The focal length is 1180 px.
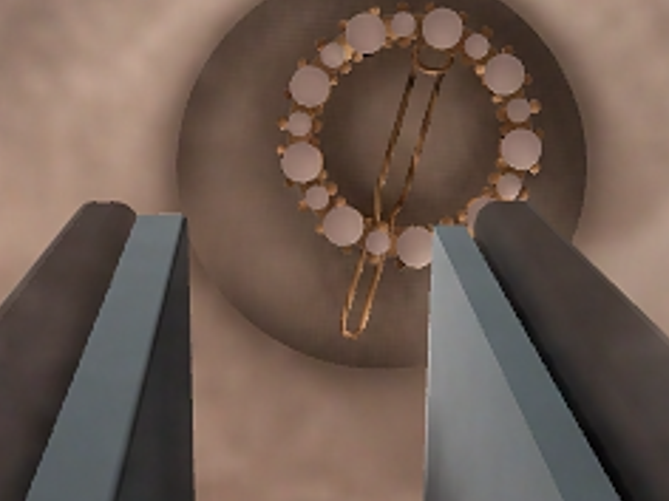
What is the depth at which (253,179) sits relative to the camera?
7.11 inches

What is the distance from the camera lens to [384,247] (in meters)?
0.172

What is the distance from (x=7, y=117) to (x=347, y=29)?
0.278 ft

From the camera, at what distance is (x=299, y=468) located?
0.147 m

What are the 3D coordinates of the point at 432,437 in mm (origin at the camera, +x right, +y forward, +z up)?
(6, 74, -12)

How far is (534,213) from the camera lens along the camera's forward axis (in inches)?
2.76

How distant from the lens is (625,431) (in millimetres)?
44

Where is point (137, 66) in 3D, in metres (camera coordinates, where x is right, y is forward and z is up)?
(-0.022, 0.129, 0.020)

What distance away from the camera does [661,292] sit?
134mm

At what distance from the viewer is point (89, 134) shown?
0.123 m

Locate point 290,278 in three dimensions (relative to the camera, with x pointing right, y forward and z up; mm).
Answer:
(-7, 184, -4)

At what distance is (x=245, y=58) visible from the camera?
17.7 centimetres

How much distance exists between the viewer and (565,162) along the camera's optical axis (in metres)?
0.179
